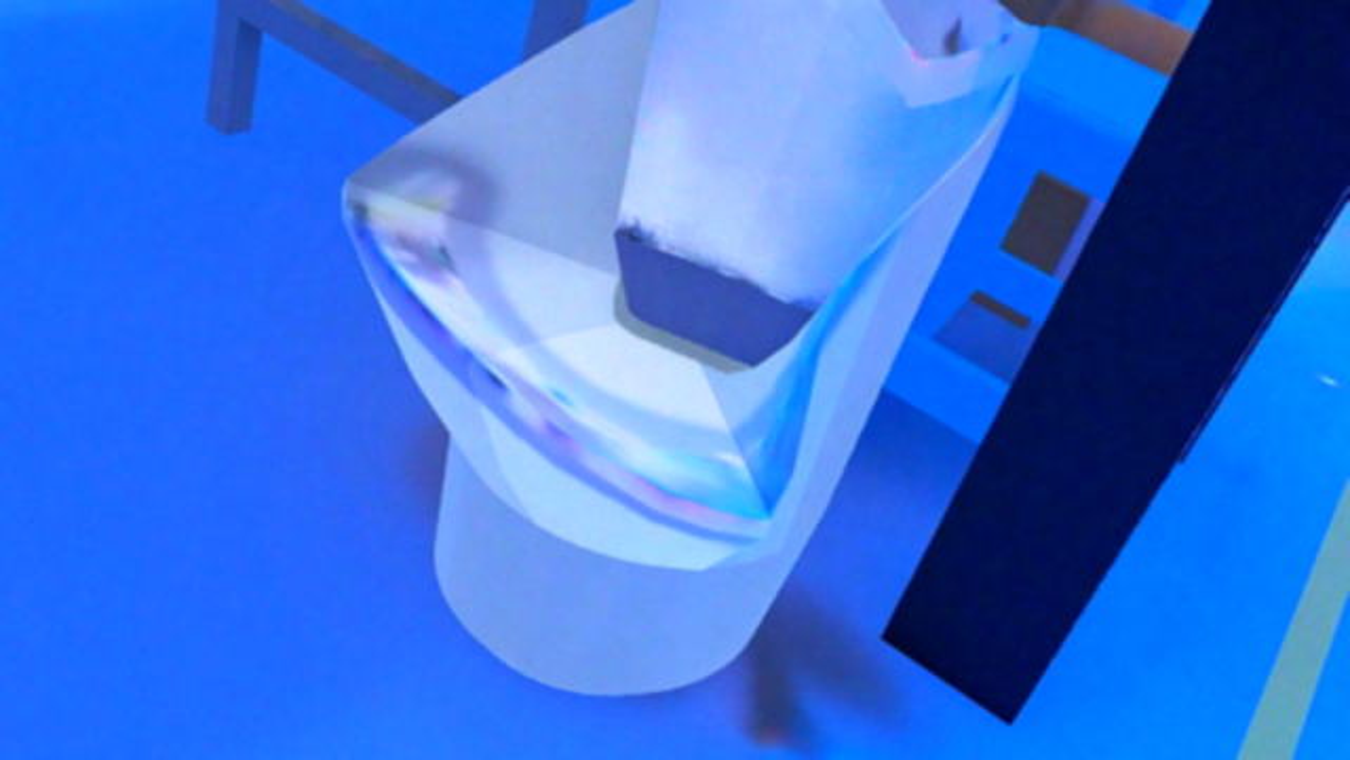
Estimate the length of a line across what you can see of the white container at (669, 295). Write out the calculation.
Physical size ≈ 38.8 cm
Edge pixels: (375, 157), (879, 394)
Apparent size = sqrt((879 - 375)^2 + (394 - 157)^2) = 557 px
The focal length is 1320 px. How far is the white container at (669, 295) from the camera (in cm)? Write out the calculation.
Distance from the camera = focal length * physical size / apparent size = 1320 * 38.8 / 557 = 91.9 cm
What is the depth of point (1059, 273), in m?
1.881
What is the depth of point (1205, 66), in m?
0.925
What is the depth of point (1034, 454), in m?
1.093
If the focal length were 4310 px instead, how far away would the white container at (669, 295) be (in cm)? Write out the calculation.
Distance from the camera = focal length * physical size / apparent size = 4310 * 38.8 / 557 = 300.2 cm
